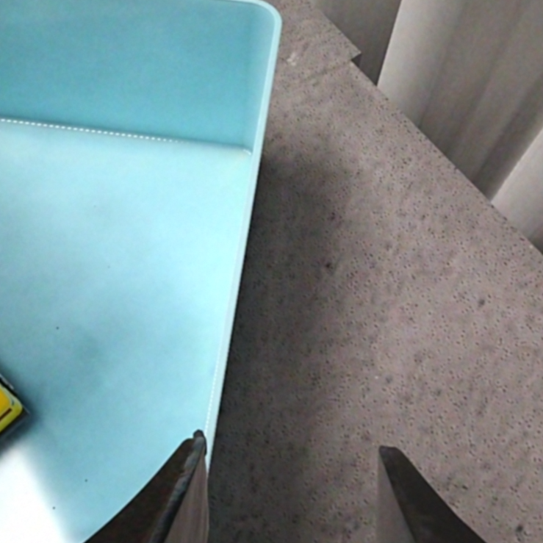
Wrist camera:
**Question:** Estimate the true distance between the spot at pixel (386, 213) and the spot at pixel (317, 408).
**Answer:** 12.9 centimeters.

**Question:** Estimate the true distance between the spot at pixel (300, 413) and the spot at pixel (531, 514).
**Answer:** 12.1 centimeters.

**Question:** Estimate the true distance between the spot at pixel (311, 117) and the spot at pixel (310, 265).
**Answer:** 11.4 centimeters.

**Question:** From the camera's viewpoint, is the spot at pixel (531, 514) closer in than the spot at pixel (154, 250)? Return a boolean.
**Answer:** True

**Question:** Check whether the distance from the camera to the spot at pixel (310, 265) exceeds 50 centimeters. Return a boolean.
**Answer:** False

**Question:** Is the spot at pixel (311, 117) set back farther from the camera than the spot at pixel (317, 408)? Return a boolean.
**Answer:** True

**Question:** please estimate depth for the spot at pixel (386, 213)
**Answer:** 32.5 centimeters.

